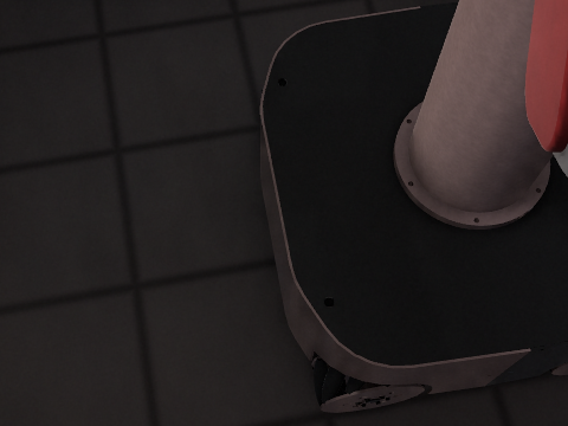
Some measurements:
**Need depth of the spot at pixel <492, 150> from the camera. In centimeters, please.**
About 76.8 cm.

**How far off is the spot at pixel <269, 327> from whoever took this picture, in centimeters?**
Around 110.8 cm.

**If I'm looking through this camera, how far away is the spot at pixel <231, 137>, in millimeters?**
It's about 1242 mm away.

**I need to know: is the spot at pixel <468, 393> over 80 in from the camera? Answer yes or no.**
no

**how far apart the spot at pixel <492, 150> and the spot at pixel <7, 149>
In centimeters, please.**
Just about 81.4 cm.

